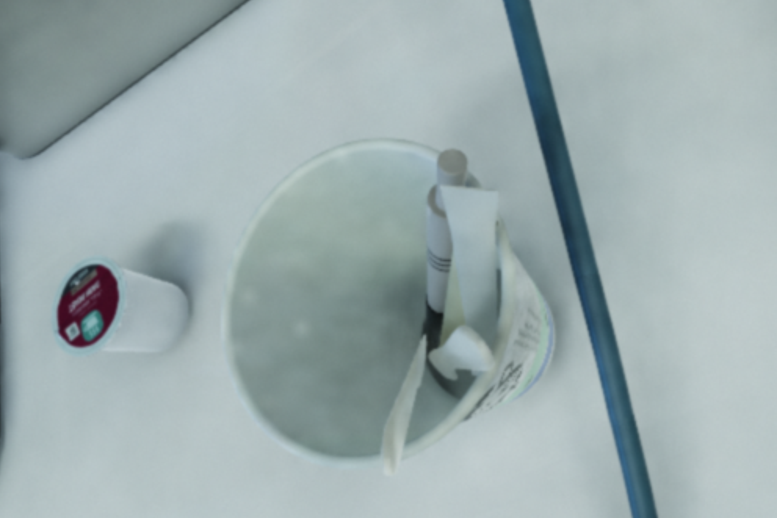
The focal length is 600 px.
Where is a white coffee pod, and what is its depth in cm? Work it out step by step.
Location: (122, 318)
Edge pixels: (115, 261), (121, 350)
Span in the image = sqrt((121 - 115)**2 + (350 - 261)**2) = 89 px
Physical span ~ 4.5 cm
Distance = focal length * physical span / span in the image = 600 * 4.5 / 89 = 30.3 cm
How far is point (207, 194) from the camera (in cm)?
34.1
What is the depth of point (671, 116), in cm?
25.6
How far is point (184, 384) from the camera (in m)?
0.318
